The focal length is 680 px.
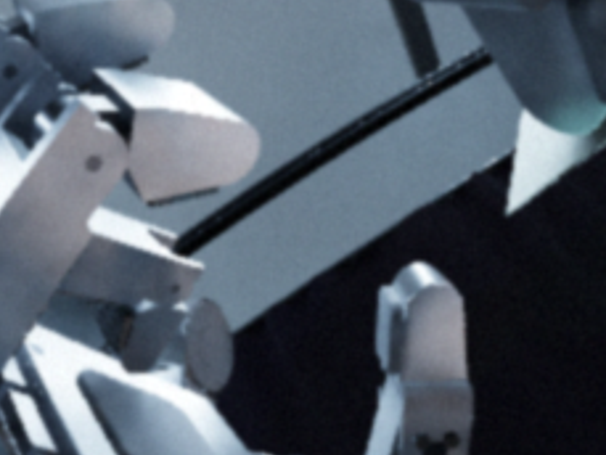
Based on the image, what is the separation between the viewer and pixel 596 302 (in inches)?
60.98

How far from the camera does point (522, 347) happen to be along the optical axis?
1559mm

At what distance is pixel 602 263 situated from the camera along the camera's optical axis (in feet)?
5.350

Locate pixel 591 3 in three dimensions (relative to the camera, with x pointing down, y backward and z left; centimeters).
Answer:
(-2.5, -6.6, -2.9)

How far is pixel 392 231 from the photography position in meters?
1.932

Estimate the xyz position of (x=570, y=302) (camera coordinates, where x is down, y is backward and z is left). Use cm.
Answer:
(17.9, -158.9, -65.8)

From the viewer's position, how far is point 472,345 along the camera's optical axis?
1.637 meters

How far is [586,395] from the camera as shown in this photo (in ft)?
4.727

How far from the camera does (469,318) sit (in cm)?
167.2

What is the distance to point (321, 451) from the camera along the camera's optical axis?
1.661 metres

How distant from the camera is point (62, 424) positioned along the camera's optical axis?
17.4 centimetres

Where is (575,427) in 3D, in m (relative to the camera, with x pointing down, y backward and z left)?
(0.443, -1.394, -0.606)
